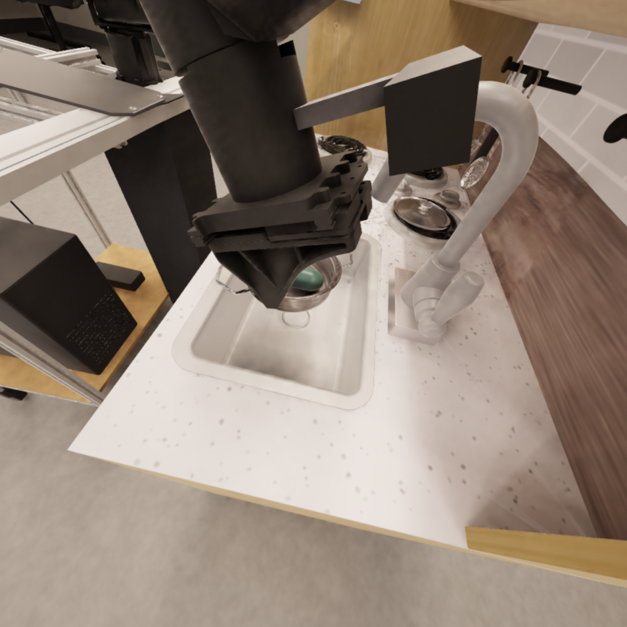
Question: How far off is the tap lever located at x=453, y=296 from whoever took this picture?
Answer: 19.8 centimetres

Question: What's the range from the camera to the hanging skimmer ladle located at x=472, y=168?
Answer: 39.7 centimetres

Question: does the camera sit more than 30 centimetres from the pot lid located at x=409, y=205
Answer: yes

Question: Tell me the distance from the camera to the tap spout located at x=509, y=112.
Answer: 14.8 centimetres

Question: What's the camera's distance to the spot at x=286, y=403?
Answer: 21.4 centimetres

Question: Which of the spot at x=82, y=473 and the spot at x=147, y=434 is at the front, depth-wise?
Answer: the spot at x=147, y=434

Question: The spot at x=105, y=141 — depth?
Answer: 32.0 centimetres

